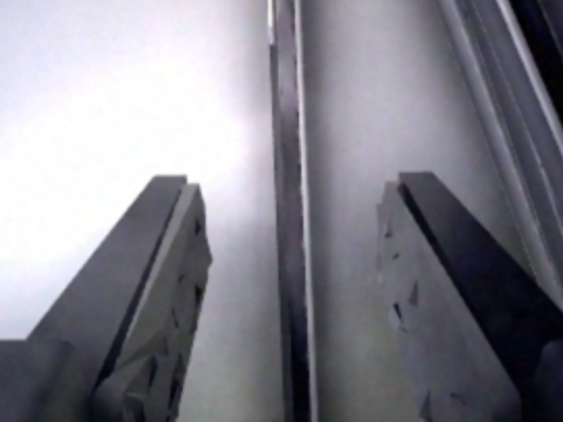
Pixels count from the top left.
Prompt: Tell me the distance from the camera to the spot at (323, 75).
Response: I'd estimate 9.2 cm.

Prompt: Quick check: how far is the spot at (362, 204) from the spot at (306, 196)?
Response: Around 1.3 cm, point to point.

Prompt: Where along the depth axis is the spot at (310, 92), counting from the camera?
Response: It's about 9.2 cm away.

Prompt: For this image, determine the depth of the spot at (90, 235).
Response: About 8.9 cm from the camera.

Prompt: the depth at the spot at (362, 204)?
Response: Maybe 9.0 cm.

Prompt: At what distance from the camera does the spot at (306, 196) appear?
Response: Approximately 8.1 cm.

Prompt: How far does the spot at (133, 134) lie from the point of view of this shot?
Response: Its depth is about 9.1 cm.

